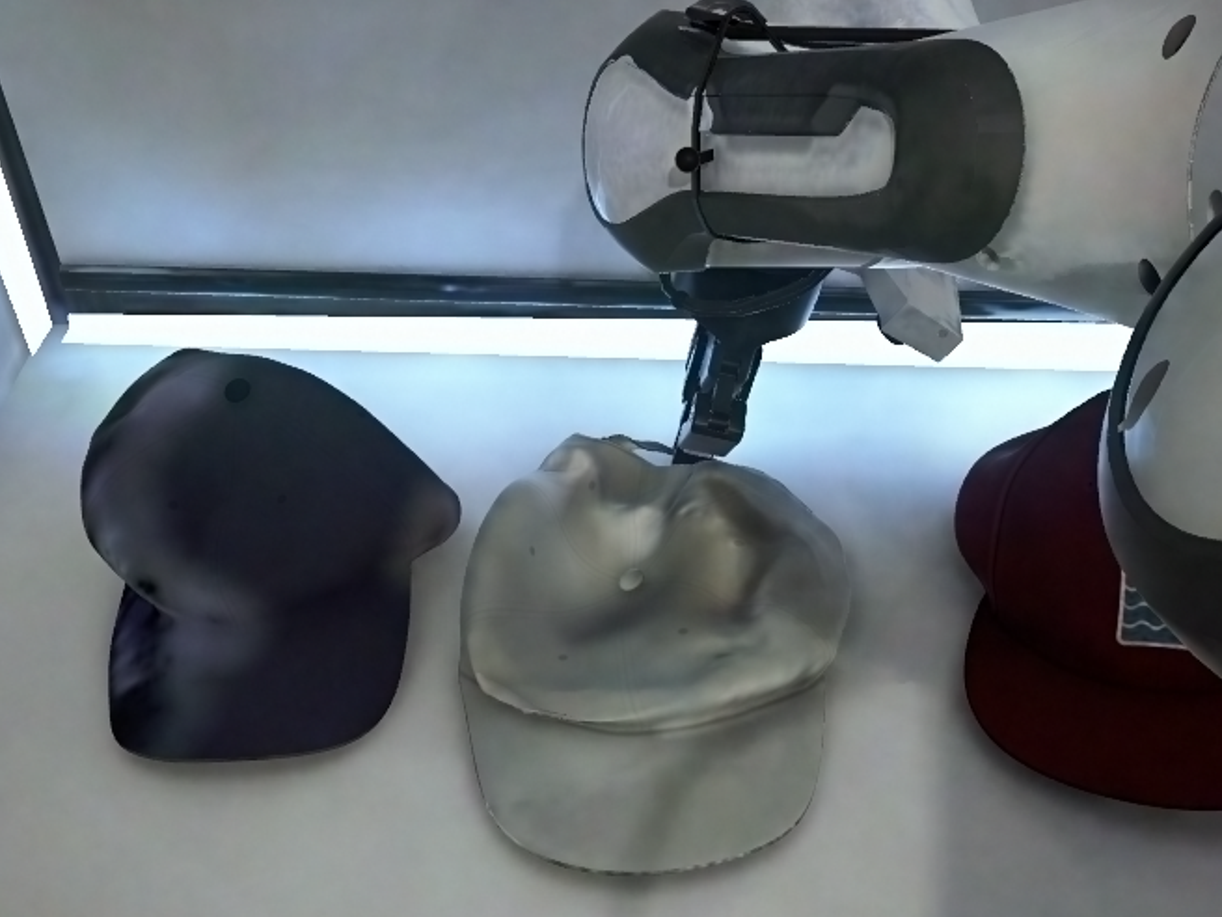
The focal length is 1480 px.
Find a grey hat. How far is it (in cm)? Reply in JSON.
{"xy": [688, 656], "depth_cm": 71.9}
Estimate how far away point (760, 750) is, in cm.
70.1
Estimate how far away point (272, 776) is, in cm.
71.1
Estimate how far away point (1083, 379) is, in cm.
93.3
